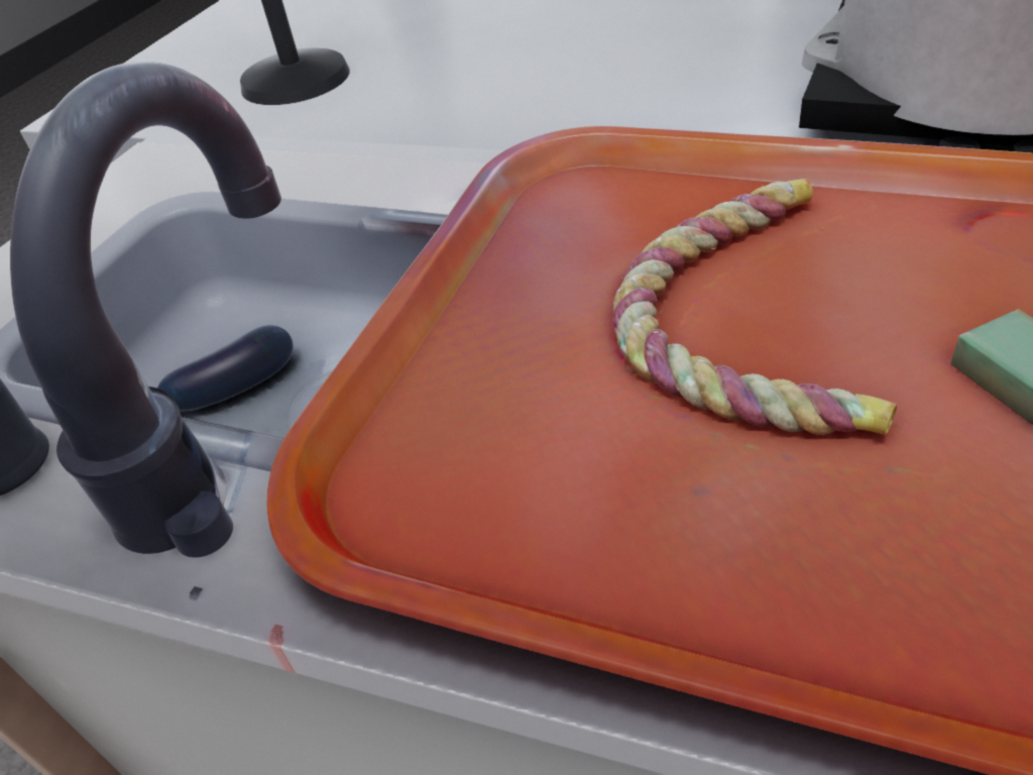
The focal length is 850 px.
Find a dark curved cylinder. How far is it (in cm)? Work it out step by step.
Pixel: (231, 375)
Endpoints: (217, 350), (240, 393)
Size in the image = √((240 − 217)² + (393 − 350)²) = 49 px
True size ≈ 2.5 cm
Depth = focal length × true size / size in the image = 850 × 2.5 / 49 = 43.4 cm
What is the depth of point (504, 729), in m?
0.259
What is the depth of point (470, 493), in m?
0.300
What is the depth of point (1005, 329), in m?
0.308
